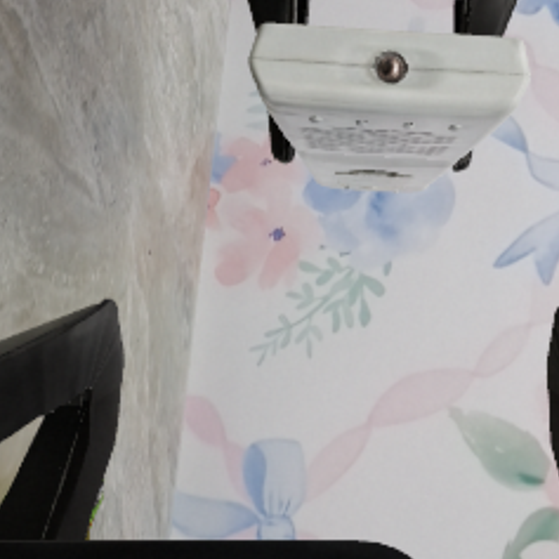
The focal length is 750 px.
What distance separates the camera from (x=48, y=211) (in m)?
0.370

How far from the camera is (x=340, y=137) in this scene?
0.157m

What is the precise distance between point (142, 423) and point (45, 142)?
0.727 ft

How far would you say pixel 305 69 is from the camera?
125 millimetres

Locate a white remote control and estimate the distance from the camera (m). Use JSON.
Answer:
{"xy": [319, 81], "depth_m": 0.125}

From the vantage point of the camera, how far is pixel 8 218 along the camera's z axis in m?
0.335

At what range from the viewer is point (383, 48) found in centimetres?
12.4

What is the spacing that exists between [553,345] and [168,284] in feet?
1.459

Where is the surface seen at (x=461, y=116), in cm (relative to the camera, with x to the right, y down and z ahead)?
(3.1, -2.8, 12.5)

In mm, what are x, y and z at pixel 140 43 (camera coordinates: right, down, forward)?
(-86, -148, 469)

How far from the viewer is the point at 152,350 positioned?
20.77 inches

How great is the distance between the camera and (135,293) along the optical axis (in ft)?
1.607

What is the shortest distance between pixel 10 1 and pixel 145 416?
288mm

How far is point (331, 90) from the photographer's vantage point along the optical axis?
125 mm

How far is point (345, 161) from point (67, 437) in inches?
4.44
